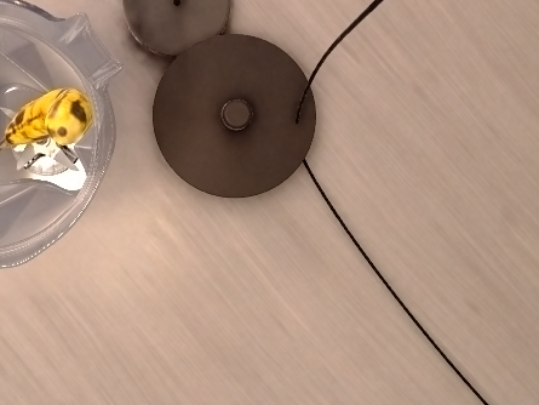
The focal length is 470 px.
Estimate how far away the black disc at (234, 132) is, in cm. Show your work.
Physical size ≈ 17.5 cm
Opposite edges: (234, 33), (234, 197)
Size in pixels = 197 - 33 = 164 px
Distance from the camera = focal length * physical size / size in pixels = 470 * 17.5 / 164 = 50.2 cm
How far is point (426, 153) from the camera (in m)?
0.537
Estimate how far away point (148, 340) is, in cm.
51.1
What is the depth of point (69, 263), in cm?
50.9
